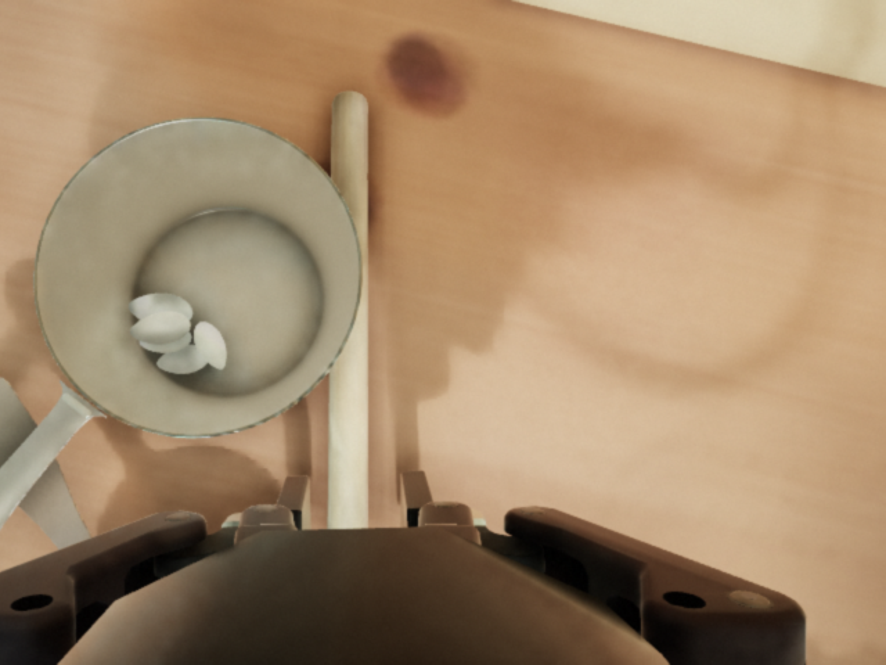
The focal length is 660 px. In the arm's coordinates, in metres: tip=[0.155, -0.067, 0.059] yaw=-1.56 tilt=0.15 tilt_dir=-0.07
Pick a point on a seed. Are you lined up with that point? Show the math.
Seed: at (208, 333)
Where the gripper would land: (356, 509)
Gap right in the picture ≈ -0.045 m
Gap up in the picture ≈ 0.053 m
Picture right, in the arm's axes = (cos(yaw), sin(yaw)) = (cos(-1.56), sin(-1.56)) = (0.011, -1.000)
Picture up, in the arm's axes = (-sin(yaw), cos(yaw)) = (1.000, 0.011)
Move = gap right · picture right + gap up · picture up = -0.045 · (0.011, -1.000) + 0.053 · (1.000, 0.011) = (0.053, 0.046) m
Goal = tip + move = (0.155, -0.067) + (0.053, 0.046) = (0.208, -0.021) m
Length of the move = √(0.053² + 0.046²) = 0.070 m
Lined up (within 0.02 m)? 0.070 ≥ 0.02, so no
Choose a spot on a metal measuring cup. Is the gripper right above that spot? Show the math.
Metal measuring cup: at (242, 273)
Where the gripper would land: (356, 509)
Gap right in the picture ≈ -0.036 m
Gap up in the picture ≈ 0.073 m
Picture right, in the arm's axes = (cos(yaw), sin(yaw)) = (cos(-1.56), sin(-1.56)) = (0.011, -1.000)
Picture up, in the arm's axes = (-sin(yaw), cos(yaw)) = (1.000, 0.011)
Move = gap right · picture right + gap up · picture up = -0.036 · (0.011, -1.000) + 0.073 · (1.000, 0.011) = (0.073, 0.037) m
Goal = tip + move = (0.155, -0.067) + (0.073, 0.037) = (0.228, -0.030) m
Length of the move = √(0.073² + 0.037²) = 0.082 m
Lined up (within 0.02 m)? 0.082 ≥ 0.02, so no
